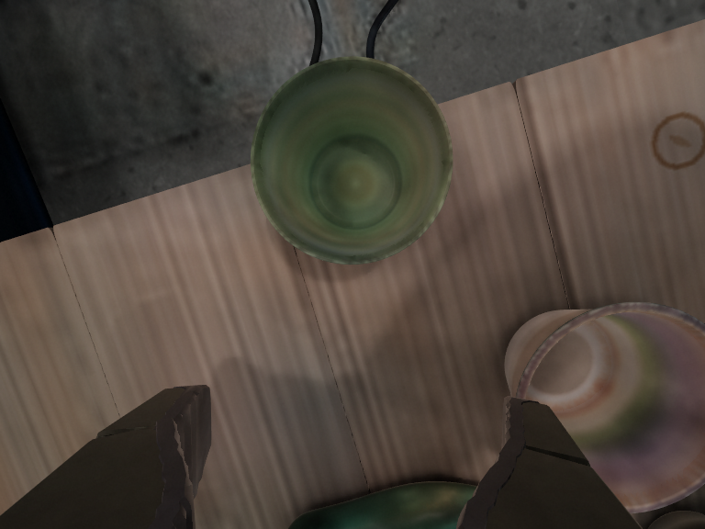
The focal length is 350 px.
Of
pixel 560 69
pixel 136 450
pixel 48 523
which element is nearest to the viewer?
pixel 48 523

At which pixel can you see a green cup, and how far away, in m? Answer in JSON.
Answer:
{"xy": [338, 155], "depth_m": 0.201}

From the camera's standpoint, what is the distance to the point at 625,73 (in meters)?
0.195

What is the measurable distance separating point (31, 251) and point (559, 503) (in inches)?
11.26

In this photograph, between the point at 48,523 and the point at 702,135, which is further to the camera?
the point at 702,135

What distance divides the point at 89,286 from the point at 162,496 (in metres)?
0.210

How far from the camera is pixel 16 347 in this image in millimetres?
225

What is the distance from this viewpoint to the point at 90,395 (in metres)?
0.227

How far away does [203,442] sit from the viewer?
118mm

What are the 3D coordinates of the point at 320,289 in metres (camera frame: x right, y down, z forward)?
(-0.019, 0.015, 0.214)

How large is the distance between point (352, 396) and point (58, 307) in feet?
0.632

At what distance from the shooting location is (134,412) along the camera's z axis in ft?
0.312

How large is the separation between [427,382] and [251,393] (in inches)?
4.34

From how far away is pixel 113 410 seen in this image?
0.228 m

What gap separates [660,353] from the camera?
0.584ft

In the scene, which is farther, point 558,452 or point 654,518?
point 654,518

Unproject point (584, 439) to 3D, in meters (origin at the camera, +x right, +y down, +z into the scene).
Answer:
(0.127, 0.096, 0.193)

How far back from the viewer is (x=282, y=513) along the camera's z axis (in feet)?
0.759
